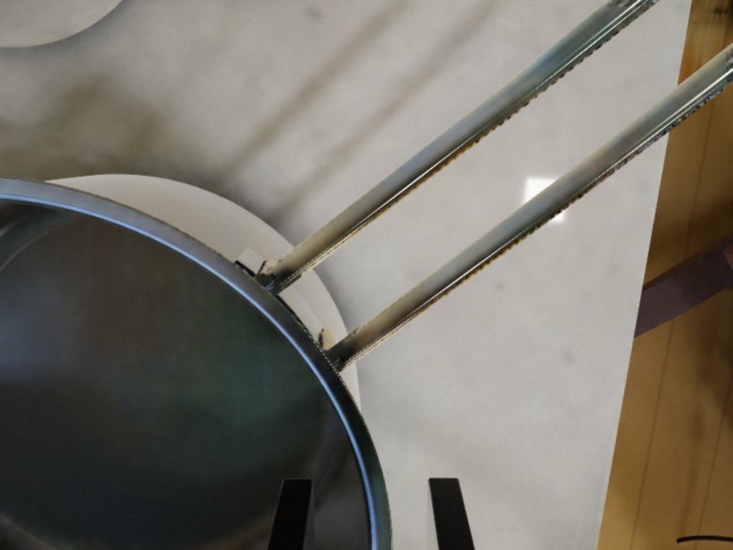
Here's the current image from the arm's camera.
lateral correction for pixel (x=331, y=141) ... left
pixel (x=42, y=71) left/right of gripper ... left
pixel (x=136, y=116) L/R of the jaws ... left
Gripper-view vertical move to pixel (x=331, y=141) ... up
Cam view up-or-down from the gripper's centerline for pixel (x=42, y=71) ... up
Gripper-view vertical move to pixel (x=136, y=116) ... up
